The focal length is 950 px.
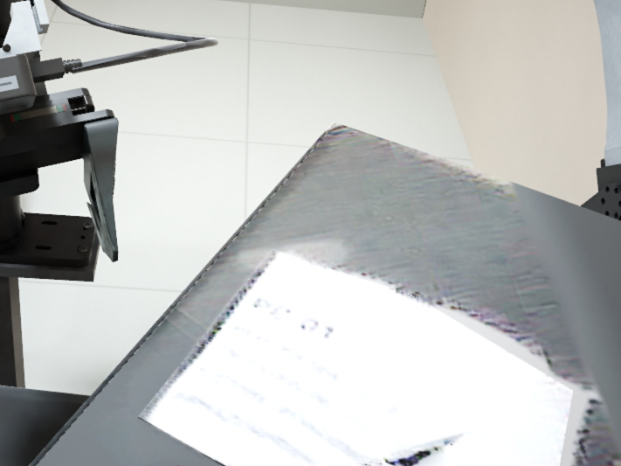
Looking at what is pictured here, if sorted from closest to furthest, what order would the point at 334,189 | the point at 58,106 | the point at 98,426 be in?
the point at 98,426, the point at 334,189, the point at 58,106

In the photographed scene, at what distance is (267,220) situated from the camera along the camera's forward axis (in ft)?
1.257

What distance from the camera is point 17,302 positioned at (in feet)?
3.204

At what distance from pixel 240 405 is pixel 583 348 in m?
0.128

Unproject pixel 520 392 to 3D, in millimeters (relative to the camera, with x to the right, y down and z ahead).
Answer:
(71, 54, 327)

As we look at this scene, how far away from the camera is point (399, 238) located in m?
0.384

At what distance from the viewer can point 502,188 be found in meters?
0.416

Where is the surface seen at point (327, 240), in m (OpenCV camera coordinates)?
(0.007, 0.003, 0.378)

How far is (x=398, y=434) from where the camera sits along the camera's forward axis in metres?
0.307

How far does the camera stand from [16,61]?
503 mm

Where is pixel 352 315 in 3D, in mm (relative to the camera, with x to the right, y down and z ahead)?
(15, 30, 346)

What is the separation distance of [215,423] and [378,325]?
0.074m

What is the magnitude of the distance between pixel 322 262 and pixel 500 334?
0.071 meters

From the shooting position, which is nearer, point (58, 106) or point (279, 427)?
point (279, 427)

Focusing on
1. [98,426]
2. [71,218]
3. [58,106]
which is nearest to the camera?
[98,426]

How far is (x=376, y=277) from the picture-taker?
364 millimetres

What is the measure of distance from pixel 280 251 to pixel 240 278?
0.89 inches

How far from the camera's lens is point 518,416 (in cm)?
31.9

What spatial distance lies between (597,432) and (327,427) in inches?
3.55

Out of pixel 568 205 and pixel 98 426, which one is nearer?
pixel 98 426

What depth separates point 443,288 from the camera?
363 mm

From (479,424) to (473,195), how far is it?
0.125m

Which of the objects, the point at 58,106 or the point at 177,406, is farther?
the point at 58,106
